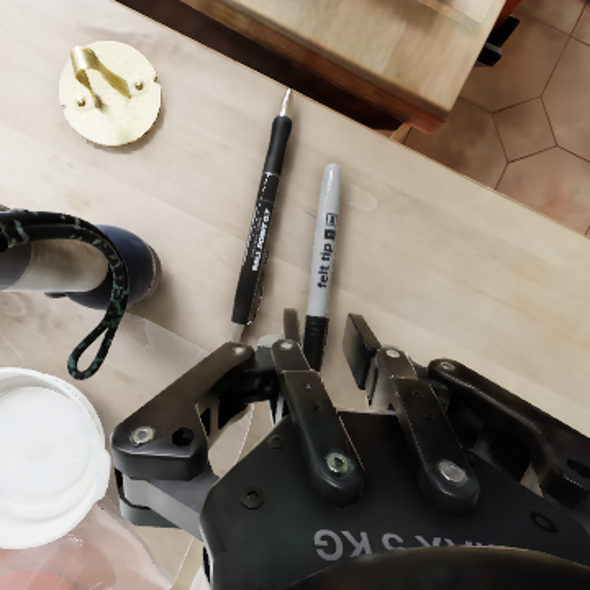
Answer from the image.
From the image, the width of the gold lid at (99, 81) is estimated at 58mm.
